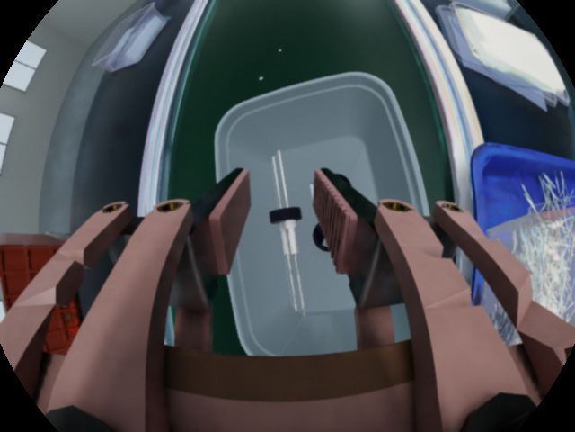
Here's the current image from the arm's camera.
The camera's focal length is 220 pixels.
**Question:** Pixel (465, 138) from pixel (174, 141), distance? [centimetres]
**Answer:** 32.3

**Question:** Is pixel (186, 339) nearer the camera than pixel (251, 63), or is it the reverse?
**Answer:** pixel (186, 339)

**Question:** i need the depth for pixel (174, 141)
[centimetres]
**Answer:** 23.8

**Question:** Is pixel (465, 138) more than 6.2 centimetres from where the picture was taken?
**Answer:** Yes.

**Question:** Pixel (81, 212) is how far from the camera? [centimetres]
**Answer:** 30.7

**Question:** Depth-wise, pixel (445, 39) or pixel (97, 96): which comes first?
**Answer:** pixel (445, 39)

